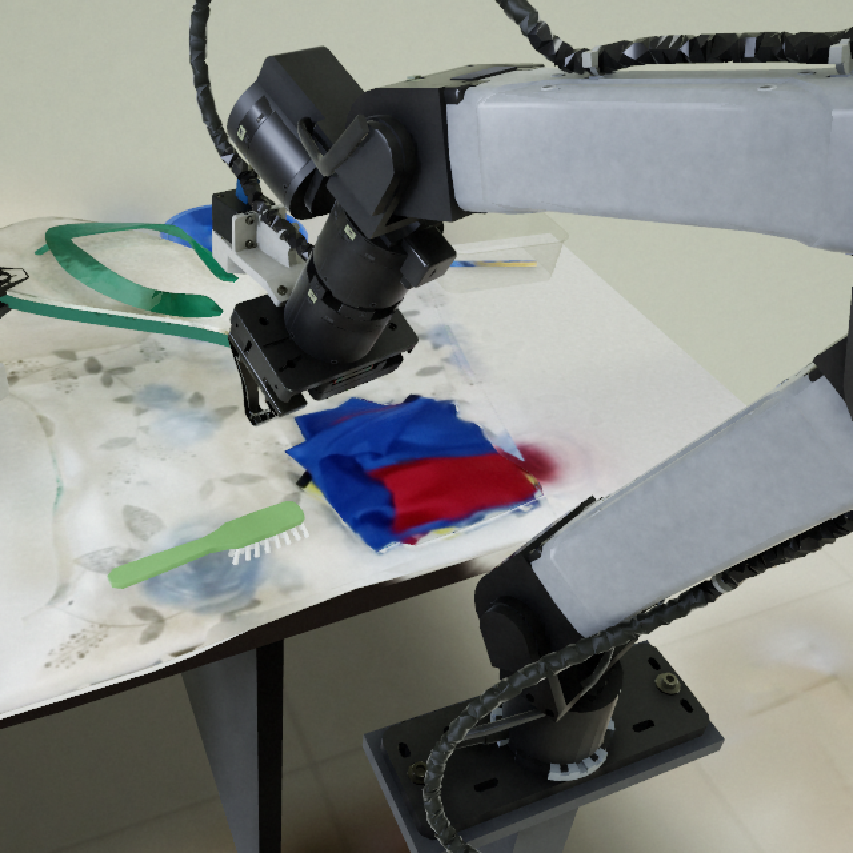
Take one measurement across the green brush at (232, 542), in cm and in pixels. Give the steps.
Real size ≈ 14.2 cm
Opposite edges: (114, 587), (304, 516)
Apparent size = √((304 - 114)² + (587 - 516)²) = 203 px
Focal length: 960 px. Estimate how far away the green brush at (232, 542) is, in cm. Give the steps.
Depth = focal length · real size / apparent size = 960 · 14.2 / 203 = 67.2 cm
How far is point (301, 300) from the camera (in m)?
0.54
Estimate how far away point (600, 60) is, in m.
0.38
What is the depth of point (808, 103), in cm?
31.0
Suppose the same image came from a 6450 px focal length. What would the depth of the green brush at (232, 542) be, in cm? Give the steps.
Depth = focal length · real size / apparent size = 6450 · 14.2 / 203 = 451.2 cm
